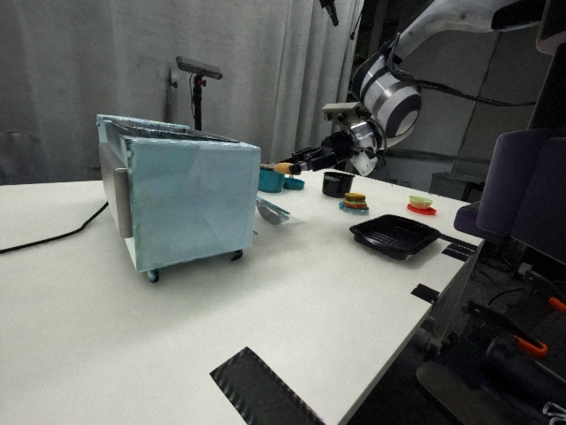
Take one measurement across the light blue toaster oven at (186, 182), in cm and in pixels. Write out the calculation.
Physical size ≈ 21.5 cm
Edge pixels: (108, 203), (259, 164)
Size in the image = √((259 − 108)² + (203 − 164)²) = 156 px
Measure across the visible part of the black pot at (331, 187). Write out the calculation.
Physical size ≈ 10.5 cm
Edge pixels: (322, 183), (350, 187)
Size in the image = √((350 − 322)² + (187 − 183)²) = 28 px
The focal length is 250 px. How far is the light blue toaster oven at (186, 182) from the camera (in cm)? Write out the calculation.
Depth = focal length × physical size / size in the image = 250 × 21.5 / 156 = 34.5 cm
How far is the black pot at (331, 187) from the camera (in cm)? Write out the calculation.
Depth = focal length × physical size / size in the image = 250 × 10.5 / 28 = 93.8 cm
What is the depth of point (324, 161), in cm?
55.9
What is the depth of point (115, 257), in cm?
42.0
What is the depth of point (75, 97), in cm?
85.2
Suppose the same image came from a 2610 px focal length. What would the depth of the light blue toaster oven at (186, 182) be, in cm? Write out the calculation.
Depth = focal length × physical size / size in the image = 2610 × 21.5 / 156 = 359.7 cm
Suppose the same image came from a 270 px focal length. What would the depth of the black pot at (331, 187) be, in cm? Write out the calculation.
Depth = focal length × physical size / size in the image = 270 × 10.5 / 28 = 101.2 cm
